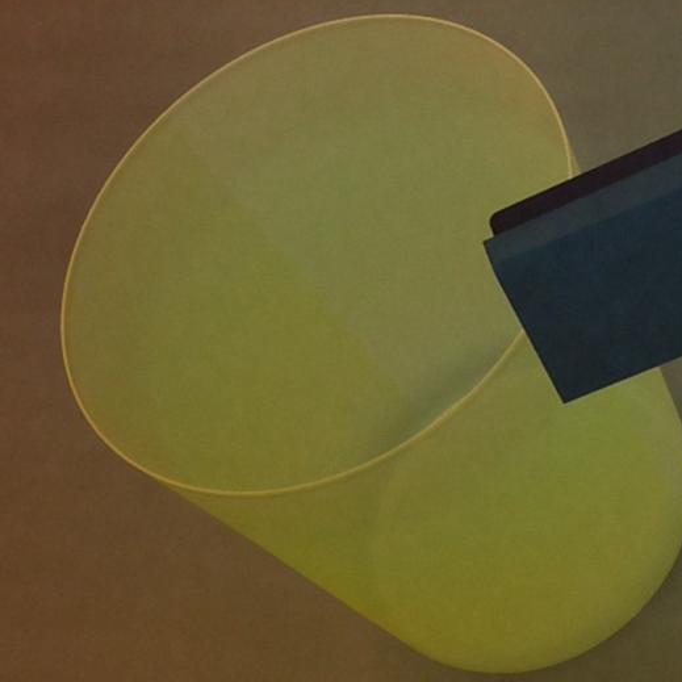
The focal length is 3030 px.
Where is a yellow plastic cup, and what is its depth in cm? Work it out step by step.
Pixel: (485, 511)
Opposite edges: (272, 553), (559, 115)
Apparent size = sqrt((559 - 272)**2 + (553 - 115)**2) = 524 px
Actual size ~ 7.3 cm
Depth = focal length * actual size / apparent size = 3030 * 7.3 / 524 = 42.2 cm
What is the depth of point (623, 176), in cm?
25.6
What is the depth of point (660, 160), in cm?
25.6
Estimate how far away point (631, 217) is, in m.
0.253
